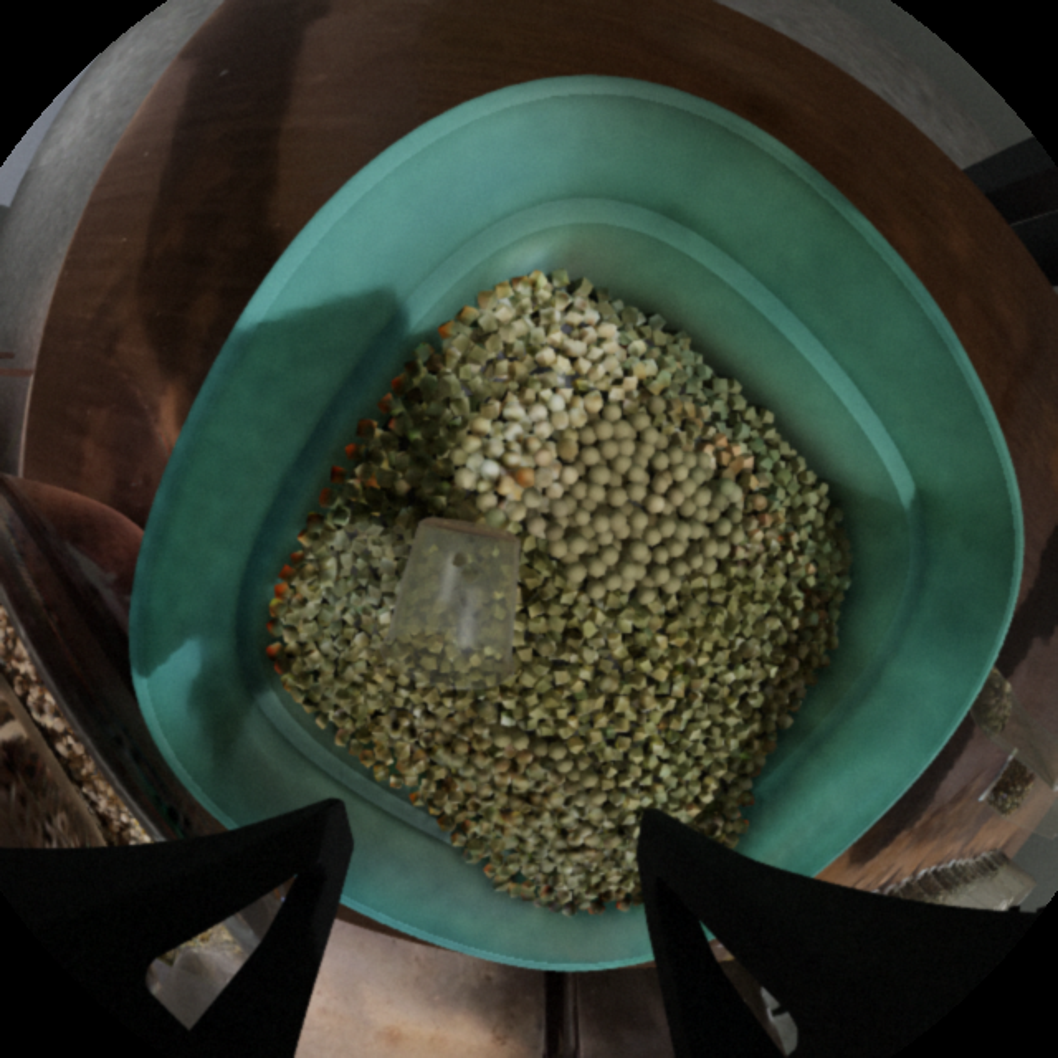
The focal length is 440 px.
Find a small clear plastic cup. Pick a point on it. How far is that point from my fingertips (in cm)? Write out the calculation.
Where the fingertips would meet: at (490, 837), depth ~ 7.4 cm
Small clear plastic cup: at (473, 652), depth ~ 12.2 cm
Ahead = object depth - fingertip depth = 12.2 - 7.4 = 4.8 cm
Right of the fingertips ~ -0.8 cm
Down from the fingertips ~ -2.8 cm
Total distance = sqrt(ahead**2 + right**2 + down**2) = sqrt(4.8**2 + (-0.8)**2 + (-2.8)**2) = 5.6 cm
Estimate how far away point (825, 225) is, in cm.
7.4
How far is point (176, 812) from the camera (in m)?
0.091
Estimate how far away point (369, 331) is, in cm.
10.9
